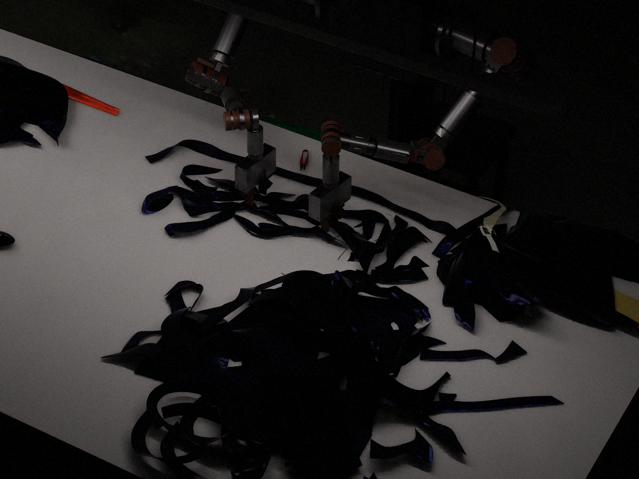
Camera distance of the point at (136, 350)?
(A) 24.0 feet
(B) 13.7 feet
(B) 13.7 feet

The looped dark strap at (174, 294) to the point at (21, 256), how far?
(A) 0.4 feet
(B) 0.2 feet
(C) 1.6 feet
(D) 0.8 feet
(C) 1.6 feet

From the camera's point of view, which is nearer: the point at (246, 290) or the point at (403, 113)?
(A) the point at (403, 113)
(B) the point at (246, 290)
(B) the point at (246, 290)

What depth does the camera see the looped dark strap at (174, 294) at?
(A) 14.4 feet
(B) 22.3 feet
(A) 14.4 feet

